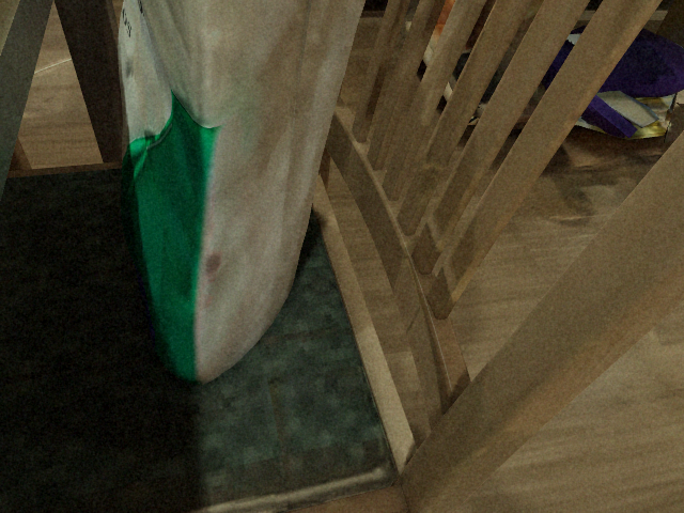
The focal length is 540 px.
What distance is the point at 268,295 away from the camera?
17.11 inches

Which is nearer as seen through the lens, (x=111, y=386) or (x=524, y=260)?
(x=111, y=386)

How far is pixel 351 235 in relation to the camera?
1.196 meters

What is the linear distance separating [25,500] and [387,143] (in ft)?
1.331

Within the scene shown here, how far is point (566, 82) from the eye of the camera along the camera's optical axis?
28.2 cm

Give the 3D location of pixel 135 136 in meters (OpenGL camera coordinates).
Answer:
(-0.139, 0.081, -0.363)

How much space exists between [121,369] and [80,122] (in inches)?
43.89

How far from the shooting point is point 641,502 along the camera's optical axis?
86.8cm

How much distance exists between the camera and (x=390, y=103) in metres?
0.481

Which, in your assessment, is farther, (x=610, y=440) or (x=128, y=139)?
(x=610, y=440)

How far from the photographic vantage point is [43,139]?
4.298 feet

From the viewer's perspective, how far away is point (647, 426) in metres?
0.957

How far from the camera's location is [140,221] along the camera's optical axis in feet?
1.168

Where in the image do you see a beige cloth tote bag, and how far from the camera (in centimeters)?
(199, 119), 23.0 centimeters

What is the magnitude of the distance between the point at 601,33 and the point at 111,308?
1.444 feet

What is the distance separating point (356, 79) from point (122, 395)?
4.481 feet

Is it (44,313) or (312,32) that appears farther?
(44,313)

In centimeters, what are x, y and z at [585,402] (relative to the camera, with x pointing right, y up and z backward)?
(44.1, -26.5, -97.7)
